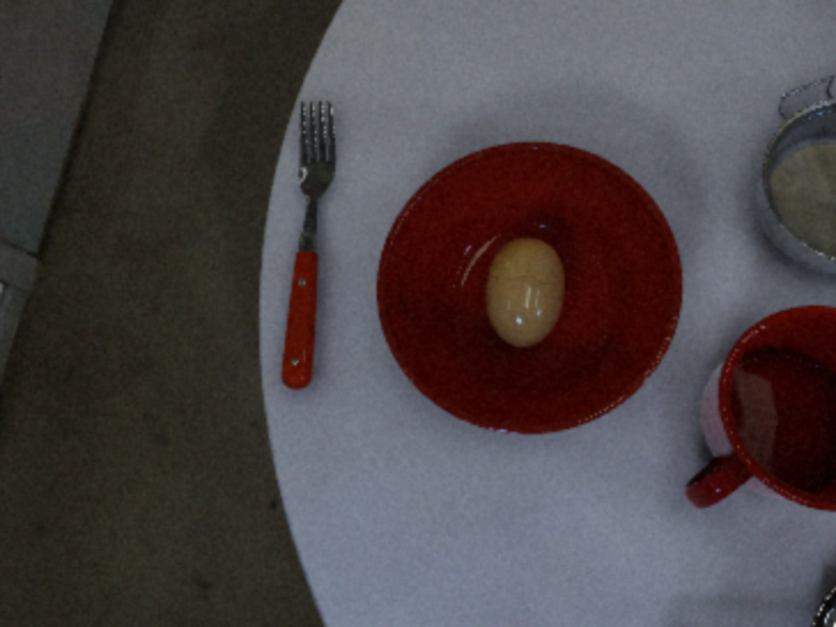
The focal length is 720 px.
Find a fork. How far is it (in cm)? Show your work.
Location: (308, 173)
Endpoints: (299, 390), (320, 101)
Apparent size = √((320 - 299)² + (390 - 101)²) = 290 px
Actual size ≈ 19.6 cm
Distance from the camera = focal length · actual size / apparent size = 720 · 19.6 / 290 = 48.7 cm
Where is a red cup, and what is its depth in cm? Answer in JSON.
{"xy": [823, 435], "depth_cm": 38.8}
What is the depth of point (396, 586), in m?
0.402
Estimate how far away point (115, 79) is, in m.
1.471
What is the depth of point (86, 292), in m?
1.335
